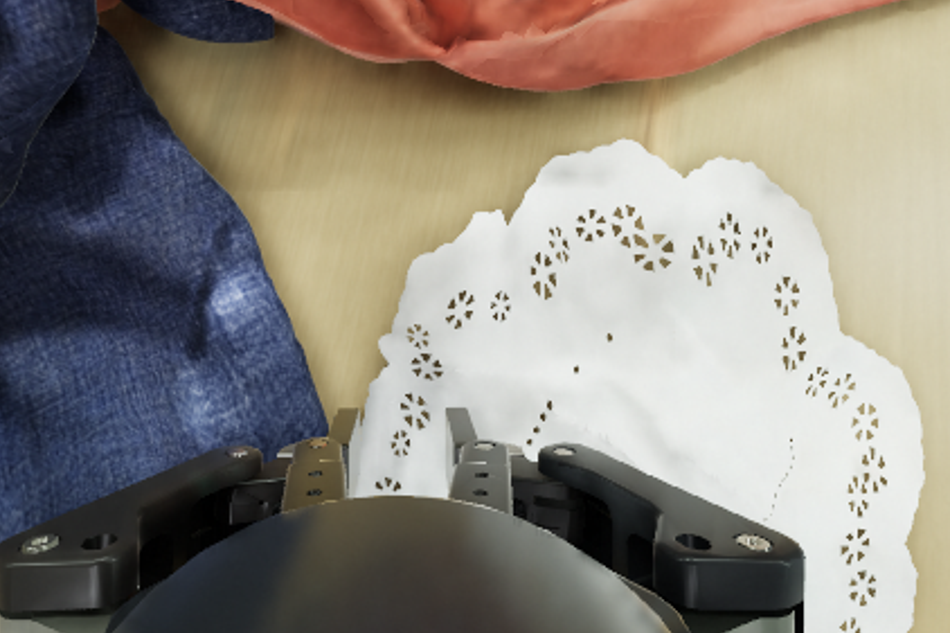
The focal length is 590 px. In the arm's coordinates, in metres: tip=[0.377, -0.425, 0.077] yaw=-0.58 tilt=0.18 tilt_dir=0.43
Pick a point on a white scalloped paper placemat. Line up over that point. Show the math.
White scalloped paper placemat: pixel (647, 388)
Spot straight below the gripper: (397, 429)
Offset right in the image ≈ 0.090 m
Offset up in the image ≈ 0.015 m
Image right, in the arm's axes = (cos(yaw), sin(yaw)) = (cos(-0.58), sin(-0.58)) = (0.836, -0.548)
Image up, in the arm's axes = (-sin(yaw), cos(yaw)) = (0.548, 0.836)
Move = offset right × image right + offset up × image up = 0.090 × (0.836, -0.548) + 0.015 × (0.548, 0.836) = (0.083, -0.037) m
Target = tip + move = (0.377, -0.425) + (0.083, -0.037) = (0.460, -0.462) m
Length of the move = √(0.083² + (-0.037)²) = 0.091 m
Already lined up (within 0.02 m)? 0.091 ≥ 0.02, so no
